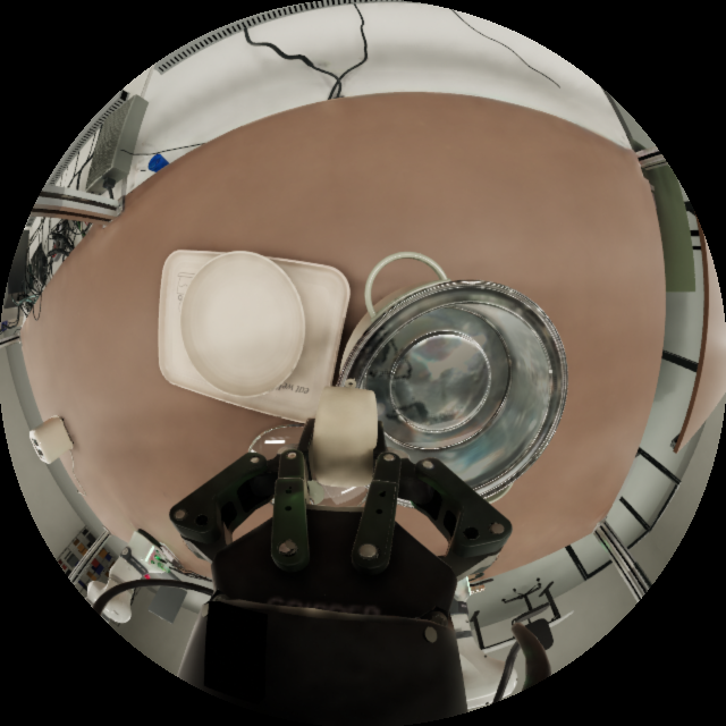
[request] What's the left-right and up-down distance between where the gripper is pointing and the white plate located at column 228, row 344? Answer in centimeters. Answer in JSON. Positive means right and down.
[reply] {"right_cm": -18.4, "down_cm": -2.6}
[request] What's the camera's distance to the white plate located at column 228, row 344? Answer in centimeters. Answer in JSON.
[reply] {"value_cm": 32.8}
